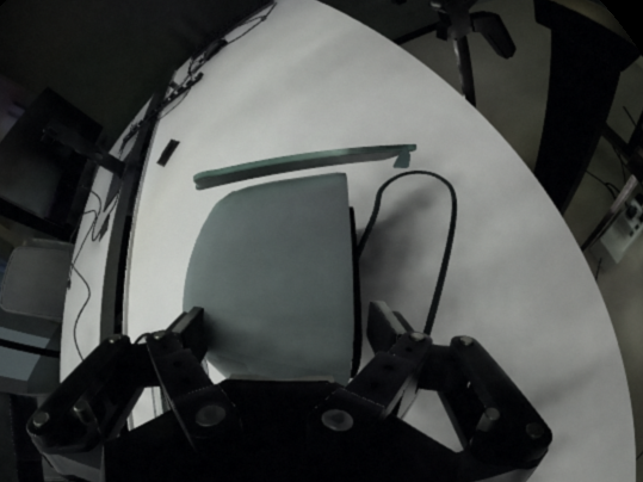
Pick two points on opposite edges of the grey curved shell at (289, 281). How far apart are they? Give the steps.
Actual span ≈ 10.0 cm
Edges: (183, 287), (359, 278)
Span in pixels = sqrt((359 - 183)^2 + (287 - 278)^2) = 176 px
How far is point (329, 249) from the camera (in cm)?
14.6
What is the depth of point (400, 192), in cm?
25.7
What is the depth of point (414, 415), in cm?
19.3
